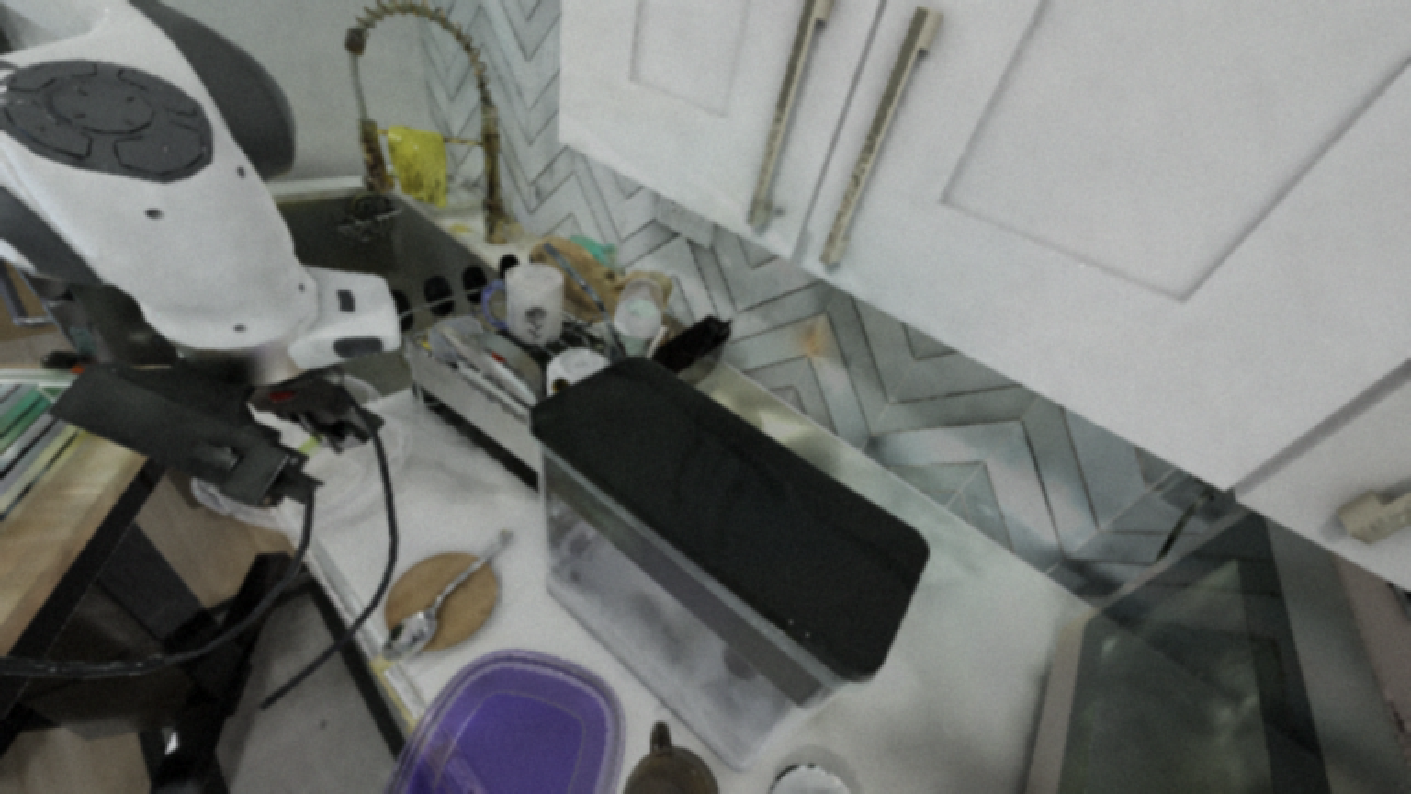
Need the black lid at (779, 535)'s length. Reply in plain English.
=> Measured end to end, the black lid at (779, 535) is approximately 28.7 cm.
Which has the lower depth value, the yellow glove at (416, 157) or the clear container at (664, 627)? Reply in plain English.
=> Between the yellow glove at (416, 157) and the clear container at (664, 627), the one that comes first in depth is the clear container.
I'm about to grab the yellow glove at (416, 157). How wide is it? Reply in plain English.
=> The estimated width of the yellow glove at (416, 157) is 9.6 cm.
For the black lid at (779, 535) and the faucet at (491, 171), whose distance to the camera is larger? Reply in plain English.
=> Of the black lid at (779, 535) and the faucet at (491, 171), the more remote from the camera is the faucet.
